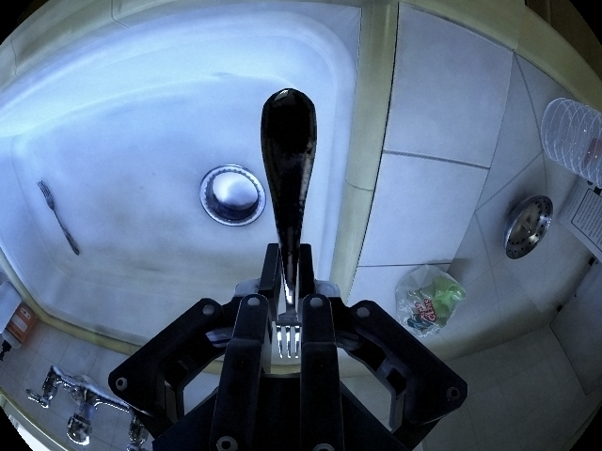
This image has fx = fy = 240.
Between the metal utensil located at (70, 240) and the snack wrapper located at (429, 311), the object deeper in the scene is the metal utensil.
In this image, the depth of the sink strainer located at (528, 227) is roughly 6.8 inches.
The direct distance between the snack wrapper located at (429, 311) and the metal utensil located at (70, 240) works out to 28.5 inches.
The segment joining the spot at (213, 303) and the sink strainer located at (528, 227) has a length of 11.2 inches.
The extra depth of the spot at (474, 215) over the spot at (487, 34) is 3.6 inches.
